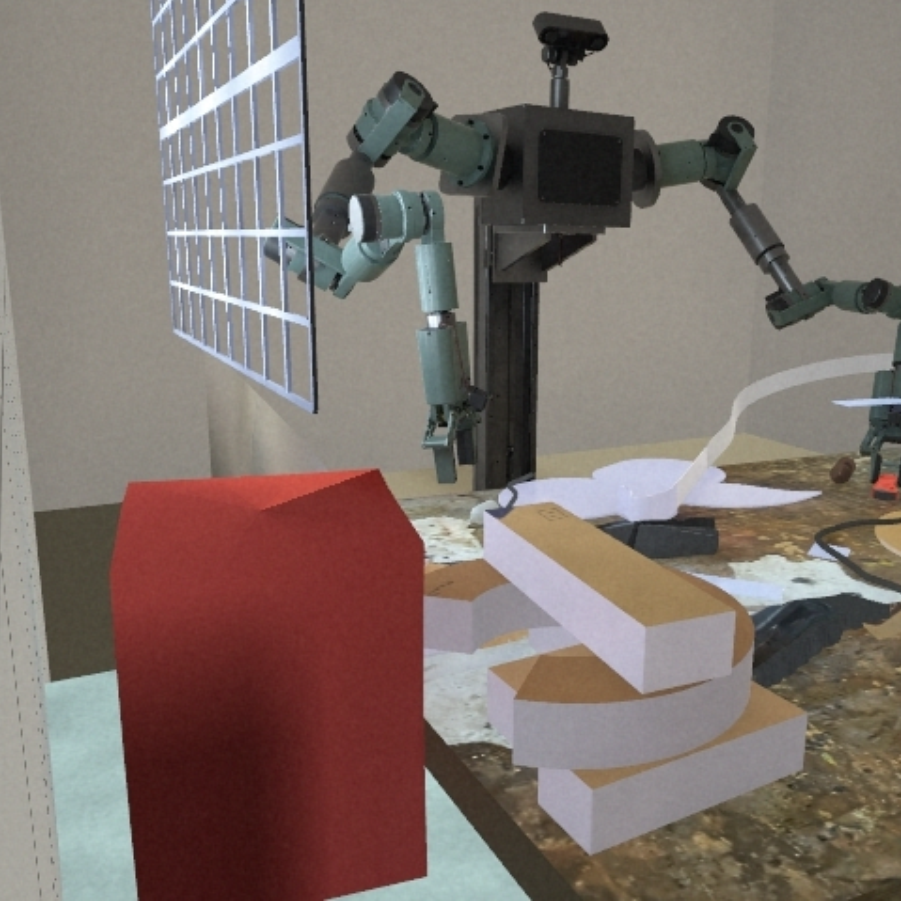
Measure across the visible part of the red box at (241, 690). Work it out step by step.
True span ≈ 19.0 cm
Opposite edges: (118, 697), (422, 680)
Span in the image = √((422 − 118)² + (697 − 680)²) = 304 px
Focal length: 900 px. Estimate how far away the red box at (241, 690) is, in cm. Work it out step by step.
Depth = focal length × true span / span in the image = 900 × 19.0 / 304 = 56.2 cm
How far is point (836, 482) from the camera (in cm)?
160.7
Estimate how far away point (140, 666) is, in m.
0.553
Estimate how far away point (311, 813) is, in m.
0.615
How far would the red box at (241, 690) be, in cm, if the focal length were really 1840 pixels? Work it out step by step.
Depth = focal length × true span / span in the image = 1840 × 19.0 / 304 = 115.0 cm
